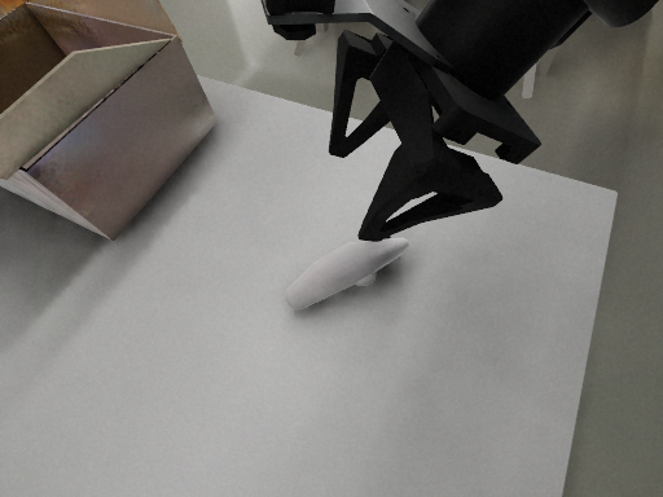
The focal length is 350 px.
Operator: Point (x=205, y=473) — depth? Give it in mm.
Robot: Approximately 286 mm
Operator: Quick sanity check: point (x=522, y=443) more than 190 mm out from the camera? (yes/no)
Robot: Yes
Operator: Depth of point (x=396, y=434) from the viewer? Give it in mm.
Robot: Approximately 287 mm
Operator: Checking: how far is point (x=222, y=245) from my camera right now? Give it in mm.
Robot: Approximately 395 mm
